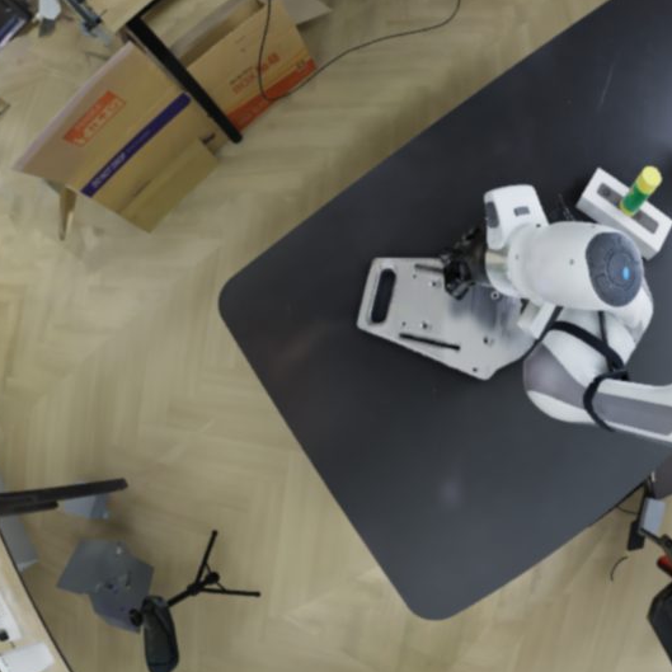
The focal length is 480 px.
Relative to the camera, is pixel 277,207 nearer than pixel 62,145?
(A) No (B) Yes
(A)
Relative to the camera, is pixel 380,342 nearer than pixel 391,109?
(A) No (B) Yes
(B)
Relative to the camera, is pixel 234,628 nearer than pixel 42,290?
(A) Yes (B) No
(A)
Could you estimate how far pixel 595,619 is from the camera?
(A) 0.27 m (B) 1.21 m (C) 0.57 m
(B)
